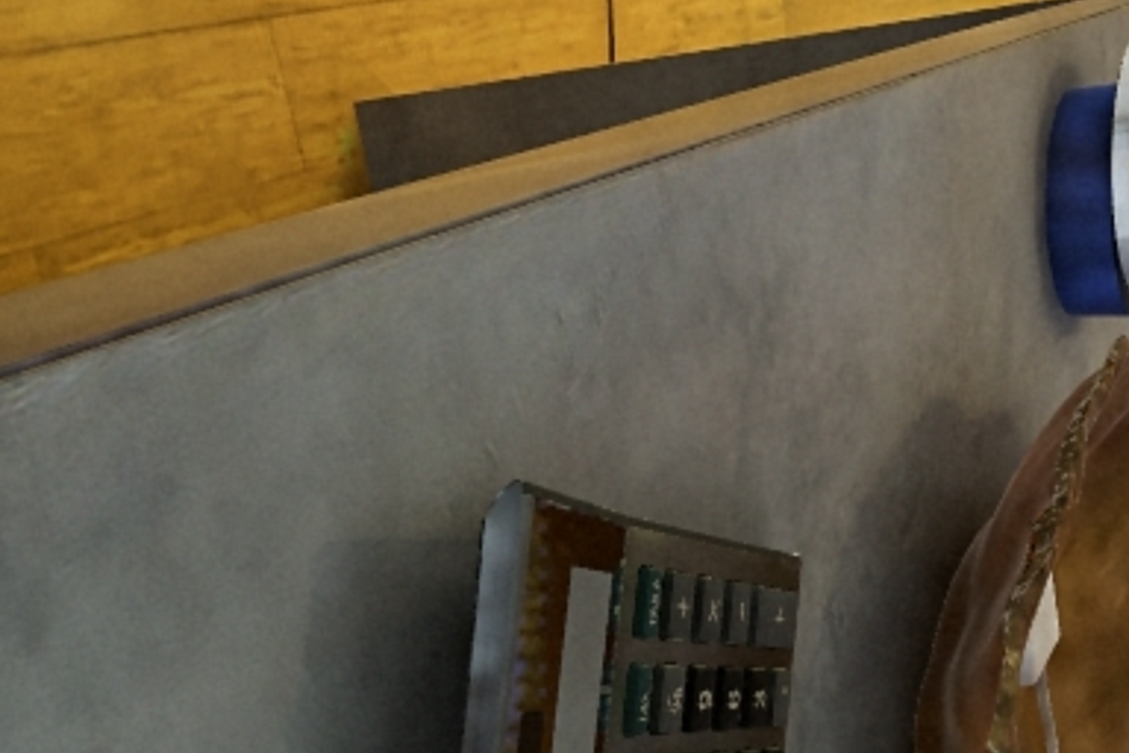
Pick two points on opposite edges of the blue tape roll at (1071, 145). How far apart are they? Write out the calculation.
True size ~ 9.3 cm
Edges: (1069, 88), (1104, 317)
Size in pixels = sqrt((1104 - 1069)**2 + (317 - 88)**2) = 232 px
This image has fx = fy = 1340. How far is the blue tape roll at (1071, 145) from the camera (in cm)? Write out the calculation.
Distance from the camera = focal length * true size / size in pixels = 1340 * 9.3 / 232 = 53.7 cm
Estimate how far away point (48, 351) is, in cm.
16.2
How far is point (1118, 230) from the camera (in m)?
0.514
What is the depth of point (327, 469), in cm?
19.7
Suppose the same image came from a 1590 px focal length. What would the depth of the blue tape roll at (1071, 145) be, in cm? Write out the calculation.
Distance from the camera = focal length * true size / size in pixels = 1590 * 9.3 / 232 = 63.7 cm
